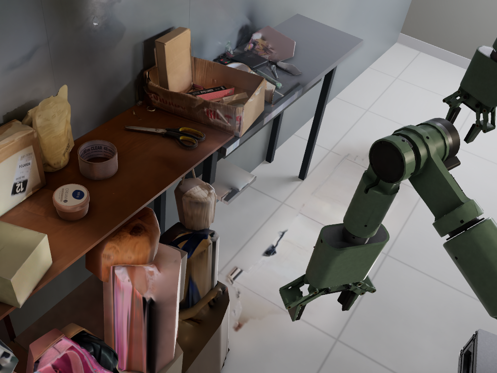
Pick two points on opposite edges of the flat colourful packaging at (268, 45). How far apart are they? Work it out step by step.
True size ≈ 14.9 cm
Edge pixels: (251, 35), (289, 57)
Apparent size = √((289 − 251)² + (57 − 35)²) = 44 px
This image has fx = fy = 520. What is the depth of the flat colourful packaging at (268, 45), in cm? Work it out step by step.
Distance = focal length × true size ÷ apparent size = 520 × 14.9 ÷ 44 = 176.1 cm
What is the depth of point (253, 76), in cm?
140.5
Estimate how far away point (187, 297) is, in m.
1.46
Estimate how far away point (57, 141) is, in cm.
115.0
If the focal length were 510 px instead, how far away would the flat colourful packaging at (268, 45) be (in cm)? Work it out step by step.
Distance = focal length × true size ÷ apparent size = 510 × 14.9 ÷ 44 = 172.7 cm
